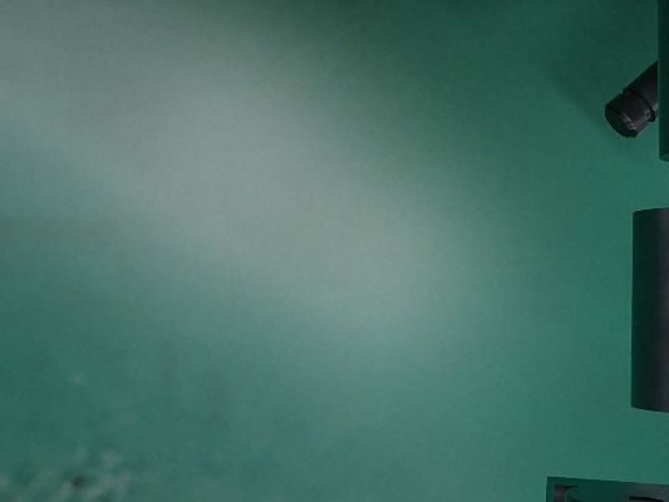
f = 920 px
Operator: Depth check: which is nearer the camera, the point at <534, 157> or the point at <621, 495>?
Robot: the point at <621, 495>
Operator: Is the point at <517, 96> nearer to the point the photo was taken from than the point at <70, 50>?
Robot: no
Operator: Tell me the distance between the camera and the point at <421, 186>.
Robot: 20.9 cm
